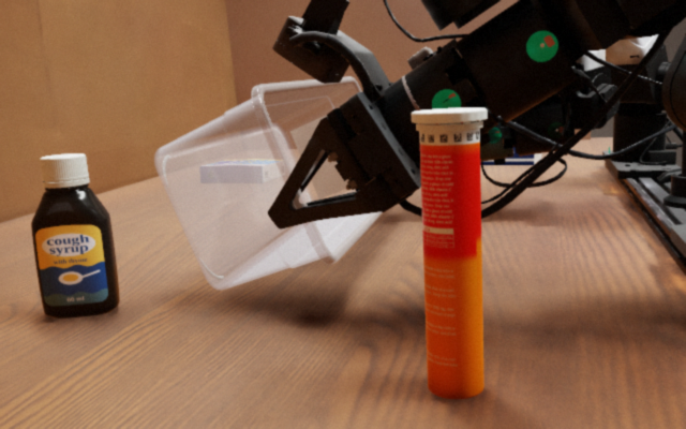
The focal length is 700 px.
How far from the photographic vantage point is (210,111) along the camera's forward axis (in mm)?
1449

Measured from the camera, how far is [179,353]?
0.410 meters

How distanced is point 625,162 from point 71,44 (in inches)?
30.70

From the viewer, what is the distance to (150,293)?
0.533m

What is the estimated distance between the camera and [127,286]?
553mm

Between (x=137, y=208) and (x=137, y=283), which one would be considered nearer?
(x=137, y=283)

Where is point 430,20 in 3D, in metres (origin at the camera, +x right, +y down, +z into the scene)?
(0.183, -0.405, 1.463)

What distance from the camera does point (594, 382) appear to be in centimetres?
34.3

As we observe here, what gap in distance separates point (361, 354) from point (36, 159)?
27.44 inches

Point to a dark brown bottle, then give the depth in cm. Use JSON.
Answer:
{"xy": [64, 241], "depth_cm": 47.1}

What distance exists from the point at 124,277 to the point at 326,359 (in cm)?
26.1

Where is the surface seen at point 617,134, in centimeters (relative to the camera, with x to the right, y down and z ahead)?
(34.9, -10.1, 88.8)

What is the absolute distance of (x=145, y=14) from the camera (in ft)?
3.976

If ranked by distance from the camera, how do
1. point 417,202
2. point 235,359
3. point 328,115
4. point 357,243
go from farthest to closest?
1. point 417,202
2. point 357,243
3. point 328,115
4. point 235,359

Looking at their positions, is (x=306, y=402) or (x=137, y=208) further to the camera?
(x=137, y=208)

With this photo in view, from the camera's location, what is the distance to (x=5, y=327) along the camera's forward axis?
18.58 inches

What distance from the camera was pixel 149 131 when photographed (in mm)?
1208

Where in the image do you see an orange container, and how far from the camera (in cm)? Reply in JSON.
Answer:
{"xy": [459, 241], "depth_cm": 31.7}

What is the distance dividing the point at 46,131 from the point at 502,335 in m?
0.756
